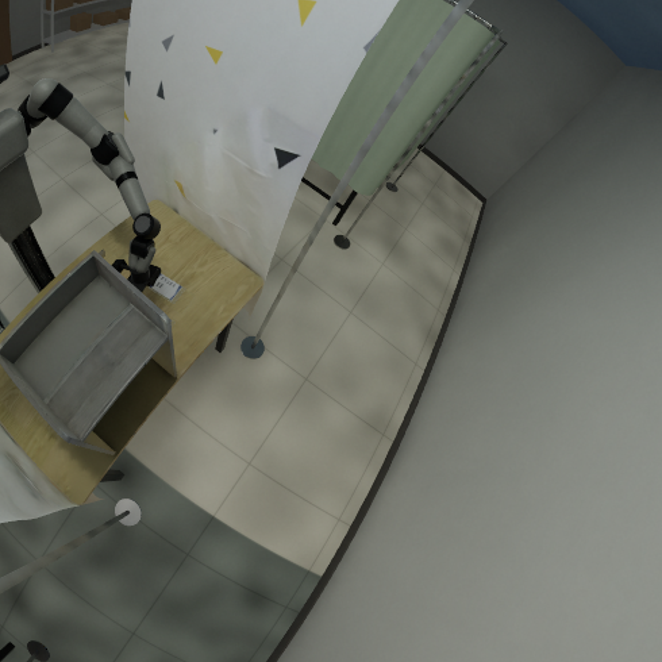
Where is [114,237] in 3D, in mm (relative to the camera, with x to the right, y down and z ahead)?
(-821, -359, 1031)

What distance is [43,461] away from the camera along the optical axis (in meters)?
0.659

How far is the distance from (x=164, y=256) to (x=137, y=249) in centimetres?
35.6

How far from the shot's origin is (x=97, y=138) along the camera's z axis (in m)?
0.623

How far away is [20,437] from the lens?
647mm

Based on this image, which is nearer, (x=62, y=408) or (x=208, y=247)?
(x=62, y=408)

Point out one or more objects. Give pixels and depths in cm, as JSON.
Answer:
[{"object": "white id card", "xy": [166, 289], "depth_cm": 104.4}]

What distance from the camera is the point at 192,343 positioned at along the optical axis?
101.2 cm

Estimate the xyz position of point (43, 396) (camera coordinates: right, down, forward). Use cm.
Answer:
(-59.9, 13.5, 49.5)

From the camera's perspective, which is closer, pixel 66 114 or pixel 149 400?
pixel 66 114

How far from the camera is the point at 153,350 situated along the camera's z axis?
0.642 meters

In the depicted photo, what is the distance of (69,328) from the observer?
1.879 ft

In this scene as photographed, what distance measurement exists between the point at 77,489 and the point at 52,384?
16.20 inches

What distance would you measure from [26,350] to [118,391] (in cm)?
25.5

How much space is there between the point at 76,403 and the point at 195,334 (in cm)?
52.7

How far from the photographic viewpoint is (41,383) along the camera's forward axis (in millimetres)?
502

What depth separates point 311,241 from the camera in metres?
1.045

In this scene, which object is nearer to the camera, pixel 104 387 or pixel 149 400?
pixel 104 387
